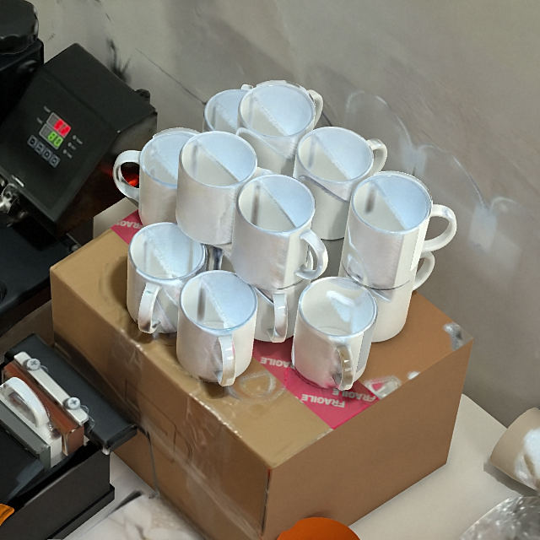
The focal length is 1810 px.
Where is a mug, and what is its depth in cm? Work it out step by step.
Location: (386, 202)
Endpoints: (346, 270), (428, 189)
Apparent span = sqrt((428 - 346)^2 + (270 - 189)^2) = 115 px
True span: about 12.2 cm
Distance = focal length * true span / apparent span = 1810 * 12.2 / 115 = 192.0 cm
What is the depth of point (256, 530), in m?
1.96
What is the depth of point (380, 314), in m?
1.92
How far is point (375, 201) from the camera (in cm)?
189.4
